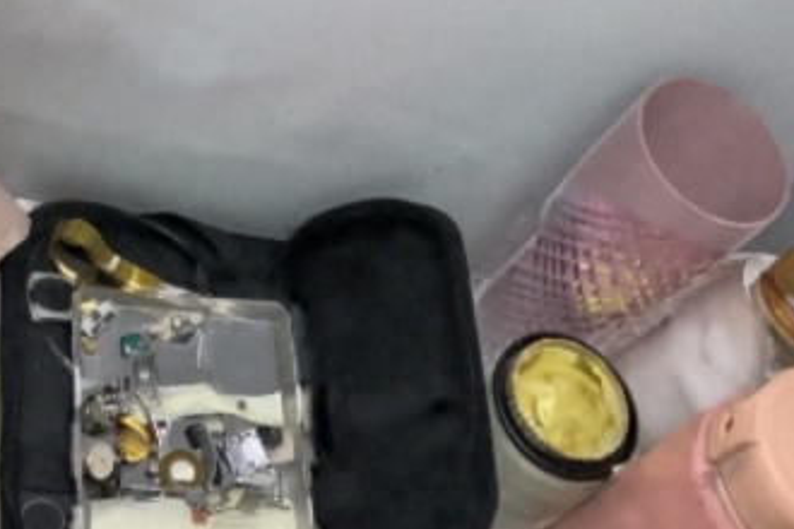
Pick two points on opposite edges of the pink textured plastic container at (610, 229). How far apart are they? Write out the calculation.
True size ≈ 7.4 cm
Endpoints: (568, 178), (670, 301)
Size in pixels = √((670 − 568)² + (301 − 178)²) = 160 px
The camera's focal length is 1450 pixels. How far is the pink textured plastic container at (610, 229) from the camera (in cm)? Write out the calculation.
Depth = focal length × true size ÷ size in pixels = 1450 × 7.4 ÷ 160 = 67.1 cm
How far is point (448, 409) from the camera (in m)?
0.661
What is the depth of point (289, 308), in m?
0.712
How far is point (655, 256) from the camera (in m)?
0.633
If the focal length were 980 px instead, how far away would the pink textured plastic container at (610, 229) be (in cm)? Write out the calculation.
Depth = focal length × true size ÷ size in pixels = 980 × 7.4 ÷ 160 = 45.3 cm
